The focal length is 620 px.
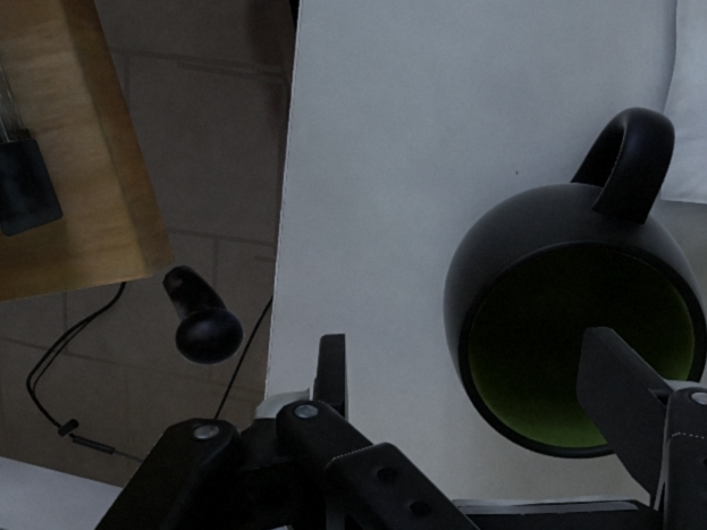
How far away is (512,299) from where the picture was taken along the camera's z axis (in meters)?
0.330

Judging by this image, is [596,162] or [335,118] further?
[335,118]

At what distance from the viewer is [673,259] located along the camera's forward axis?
0.217m

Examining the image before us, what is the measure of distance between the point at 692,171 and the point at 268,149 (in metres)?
0.899

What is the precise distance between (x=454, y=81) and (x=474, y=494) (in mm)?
243

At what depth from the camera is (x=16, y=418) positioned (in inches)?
55.30

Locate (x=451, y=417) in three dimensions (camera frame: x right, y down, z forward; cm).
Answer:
(5.8, 9.1, 36.5)

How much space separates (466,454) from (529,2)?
0.248 metres

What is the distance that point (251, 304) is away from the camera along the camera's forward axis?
1211 millimetres

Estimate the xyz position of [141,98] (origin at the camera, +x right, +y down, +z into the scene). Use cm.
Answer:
(-37.3, -29.1, 113.3)

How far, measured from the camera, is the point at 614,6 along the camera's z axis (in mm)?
290

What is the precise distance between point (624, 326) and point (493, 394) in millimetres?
83

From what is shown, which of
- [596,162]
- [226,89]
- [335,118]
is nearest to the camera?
[596,162]

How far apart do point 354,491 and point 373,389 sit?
0.284m

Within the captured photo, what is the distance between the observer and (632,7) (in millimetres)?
288

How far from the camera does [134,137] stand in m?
0.315

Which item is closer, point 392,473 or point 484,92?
point 392,473

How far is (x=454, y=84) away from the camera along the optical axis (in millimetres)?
312

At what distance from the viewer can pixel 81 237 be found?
0.308 meters

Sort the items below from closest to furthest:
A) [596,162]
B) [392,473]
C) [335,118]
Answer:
[392,473] < [596,162] < [335,118]

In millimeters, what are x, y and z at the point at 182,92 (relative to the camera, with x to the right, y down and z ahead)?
(-297, -297, 1116)

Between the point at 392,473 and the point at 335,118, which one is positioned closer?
the point at 392,473

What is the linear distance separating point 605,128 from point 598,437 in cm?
12.9
